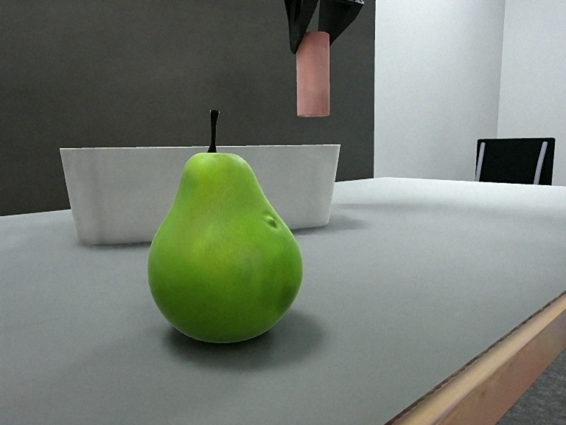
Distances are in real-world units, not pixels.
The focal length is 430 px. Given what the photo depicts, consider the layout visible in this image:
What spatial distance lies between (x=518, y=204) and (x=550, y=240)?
0.247 meters

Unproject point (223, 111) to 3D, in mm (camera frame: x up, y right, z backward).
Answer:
(195, -114, -831)

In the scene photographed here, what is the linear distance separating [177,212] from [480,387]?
13.9 cm

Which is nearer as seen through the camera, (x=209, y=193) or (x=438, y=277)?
(x=209, y=193)

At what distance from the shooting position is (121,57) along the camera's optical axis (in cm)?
69.0

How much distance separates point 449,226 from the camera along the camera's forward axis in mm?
460

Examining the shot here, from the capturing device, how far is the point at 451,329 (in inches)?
8.07

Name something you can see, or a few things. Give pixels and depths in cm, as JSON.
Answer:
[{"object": "green pear", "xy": [203, 269], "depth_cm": 17.0}, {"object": "pink cylinder", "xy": [312, 51], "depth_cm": 55.7}]

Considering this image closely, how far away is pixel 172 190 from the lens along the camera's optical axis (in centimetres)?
39.3

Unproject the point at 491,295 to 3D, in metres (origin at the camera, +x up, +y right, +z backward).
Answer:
(-0.048, 0.121, -0.250)

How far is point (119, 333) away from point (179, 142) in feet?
1.988

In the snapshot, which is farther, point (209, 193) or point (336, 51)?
point (336, 51)

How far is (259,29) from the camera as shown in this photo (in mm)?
874

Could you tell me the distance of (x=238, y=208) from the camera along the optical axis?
0.605 ft

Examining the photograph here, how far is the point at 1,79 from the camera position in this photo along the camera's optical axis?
584 mm

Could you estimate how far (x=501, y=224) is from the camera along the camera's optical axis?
0.465 m

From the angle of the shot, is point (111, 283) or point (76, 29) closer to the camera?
point (111, 283)

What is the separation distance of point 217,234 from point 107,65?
60.9 centimetres
